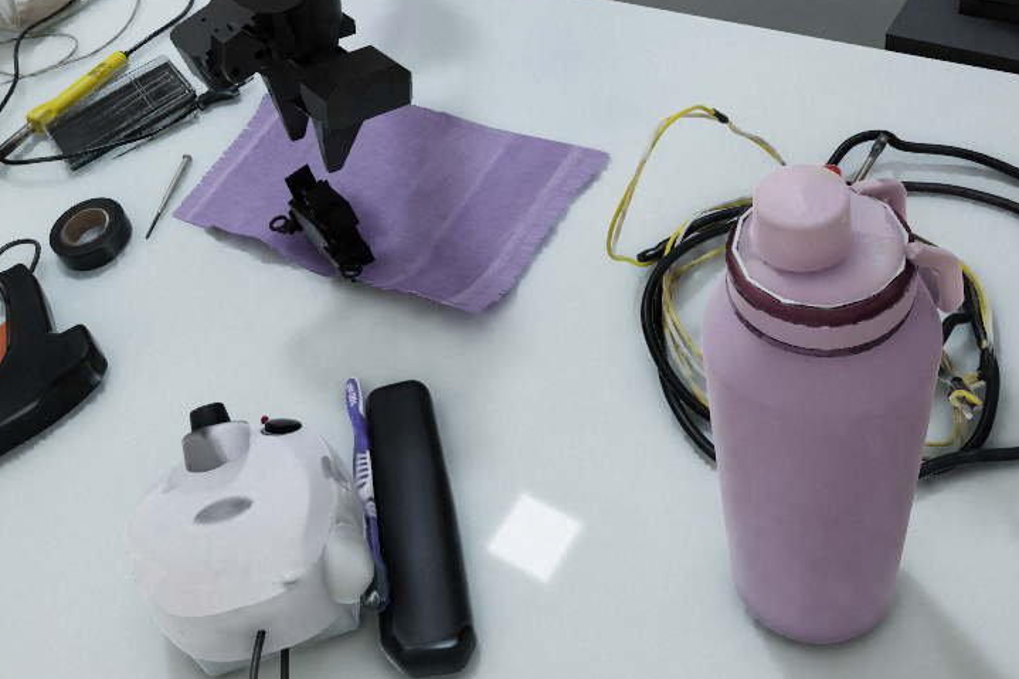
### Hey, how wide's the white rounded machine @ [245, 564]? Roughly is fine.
13 centimetres

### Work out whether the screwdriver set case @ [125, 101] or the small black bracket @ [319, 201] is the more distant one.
the screwdriver set case

